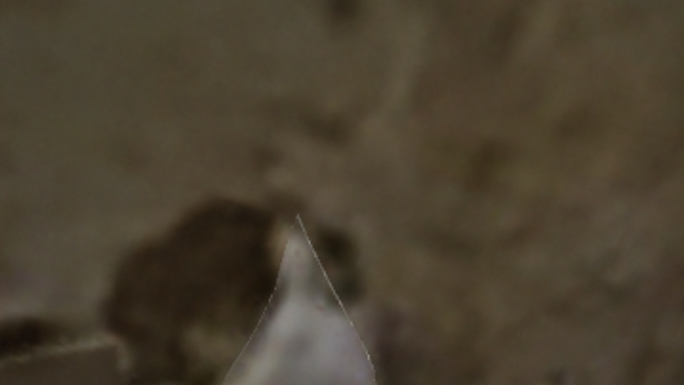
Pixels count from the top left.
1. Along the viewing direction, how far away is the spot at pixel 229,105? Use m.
The camera is 0.115 meters from the spot at pixel 229,105.
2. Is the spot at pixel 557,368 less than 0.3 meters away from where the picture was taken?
Yes
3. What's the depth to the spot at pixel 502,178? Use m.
It's about 0.120 meters away.
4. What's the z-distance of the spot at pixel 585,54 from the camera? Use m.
The spot at pixel 585,54 sits about 0.116 meters away.
